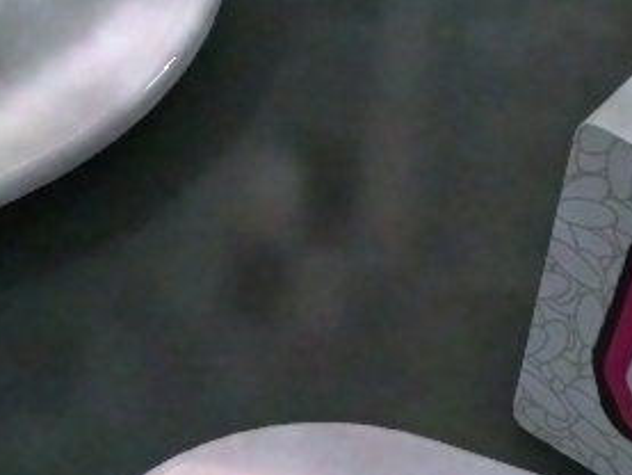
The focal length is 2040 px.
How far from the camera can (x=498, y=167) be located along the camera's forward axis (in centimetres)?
20.7

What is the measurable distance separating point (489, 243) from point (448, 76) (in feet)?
0.081

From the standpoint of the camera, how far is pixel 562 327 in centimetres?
17.1

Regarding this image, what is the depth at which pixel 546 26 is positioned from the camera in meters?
0.224

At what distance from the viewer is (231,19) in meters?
0.220

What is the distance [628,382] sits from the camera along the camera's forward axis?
0.558 ft

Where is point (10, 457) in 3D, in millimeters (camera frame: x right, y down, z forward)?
(-26, 19, 176)

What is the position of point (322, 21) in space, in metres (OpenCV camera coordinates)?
(0.001, -0.023, 0.221)

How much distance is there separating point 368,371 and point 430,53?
0.046 metres

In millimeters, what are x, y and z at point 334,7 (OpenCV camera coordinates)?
(2, -25, 223)

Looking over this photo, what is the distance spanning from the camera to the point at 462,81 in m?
0.216

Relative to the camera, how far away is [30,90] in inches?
7.81

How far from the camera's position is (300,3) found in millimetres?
223

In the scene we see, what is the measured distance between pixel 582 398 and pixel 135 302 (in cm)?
4.3

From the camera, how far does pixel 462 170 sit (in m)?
0.206
